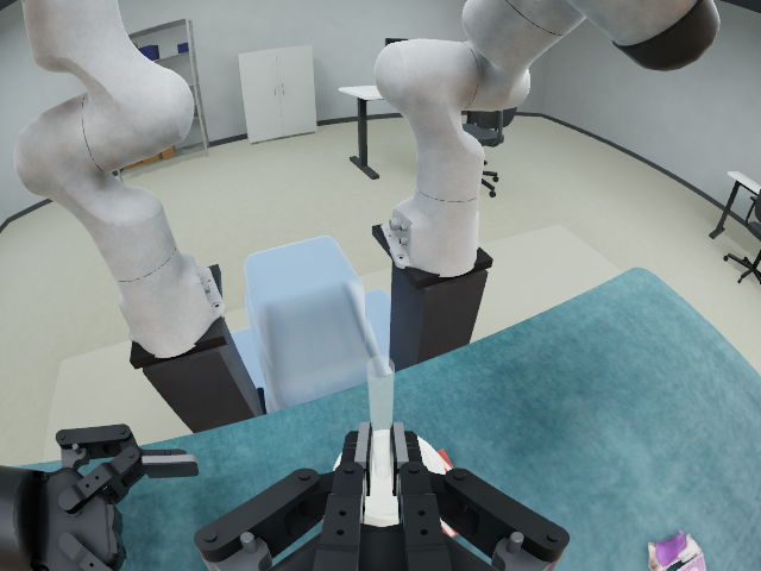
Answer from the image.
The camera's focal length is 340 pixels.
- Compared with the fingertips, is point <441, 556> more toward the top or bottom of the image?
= bottom
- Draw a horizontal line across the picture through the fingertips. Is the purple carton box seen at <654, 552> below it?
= yes
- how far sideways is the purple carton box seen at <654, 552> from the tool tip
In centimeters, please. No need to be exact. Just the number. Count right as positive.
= 33
